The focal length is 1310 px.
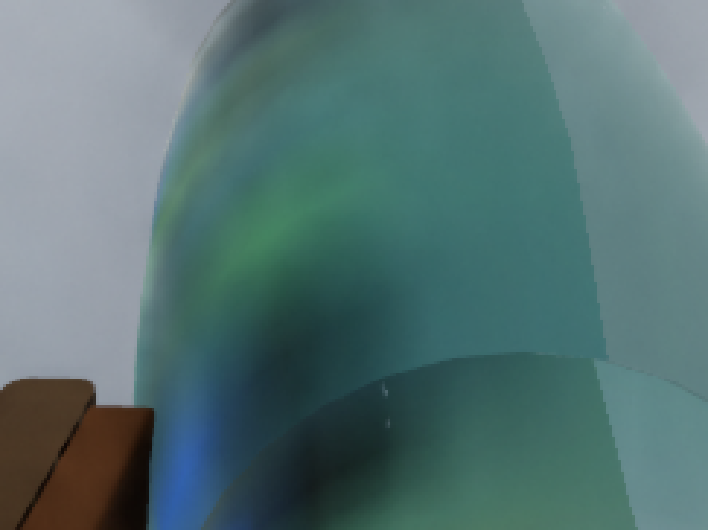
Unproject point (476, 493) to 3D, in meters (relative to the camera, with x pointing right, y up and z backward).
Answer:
(0.004, -0.007, -0.043)

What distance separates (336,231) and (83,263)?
0.092 m

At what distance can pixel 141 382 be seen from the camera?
6.7 centimetres

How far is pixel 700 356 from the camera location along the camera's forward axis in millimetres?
52

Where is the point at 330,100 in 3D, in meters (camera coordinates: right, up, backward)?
(-0.001, 0.009, -0.070)

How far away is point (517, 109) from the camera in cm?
6.5

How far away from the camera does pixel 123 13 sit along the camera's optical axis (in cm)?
13.6

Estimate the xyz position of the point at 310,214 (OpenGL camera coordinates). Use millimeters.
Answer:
(-2, 2, -61)

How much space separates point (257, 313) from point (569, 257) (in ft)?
0.045

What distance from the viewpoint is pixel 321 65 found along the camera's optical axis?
75mm

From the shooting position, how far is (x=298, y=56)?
3.11 inches

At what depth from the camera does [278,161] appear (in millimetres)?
67

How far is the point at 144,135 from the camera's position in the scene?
14.1cm

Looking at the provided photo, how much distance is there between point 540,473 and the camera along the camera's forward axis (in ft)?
0.143
